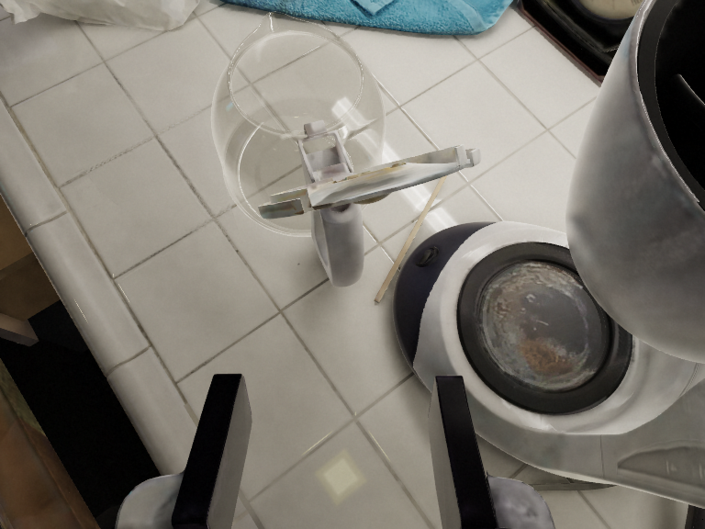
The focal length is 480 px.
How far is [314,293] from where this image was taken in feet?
1.406

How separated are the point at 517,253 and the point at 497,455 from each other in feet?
0.540

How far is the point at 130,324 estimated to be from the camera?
1.352 feet

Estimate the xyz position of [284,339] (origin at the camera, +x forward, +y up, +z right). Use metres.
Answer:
(0.413, -0.065, -0.059)

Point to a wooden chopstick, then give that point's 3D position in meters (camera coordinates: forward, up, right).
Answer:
(410, 238), at (0.447, 0.024, 0.055)

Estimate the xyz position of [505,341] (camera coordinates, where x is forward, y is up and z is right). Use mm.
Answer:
(367, -59, 117)

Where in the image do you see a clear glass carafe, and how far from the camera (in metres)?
[304,178], 0.349 metres

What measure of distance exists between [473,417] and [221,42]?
455 millimetres

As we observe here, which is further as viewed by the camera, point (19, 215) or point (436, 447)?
point (19, 215)

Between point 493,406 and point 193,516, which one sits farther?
point 493,406

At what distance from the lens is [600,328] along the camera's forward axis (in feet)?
1.227

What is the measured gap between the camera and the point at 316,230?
39.0cm

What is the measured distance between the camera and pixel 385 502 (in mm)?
373

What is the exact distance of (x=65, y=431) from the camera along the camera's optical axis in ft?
2.789

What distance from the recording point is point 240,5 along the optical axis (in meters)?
0.531

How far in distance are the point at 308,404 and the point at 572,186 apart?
27.8 cm

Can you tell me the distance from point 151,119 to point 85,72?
95 mm

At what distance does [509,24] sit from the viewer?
0.549 metres
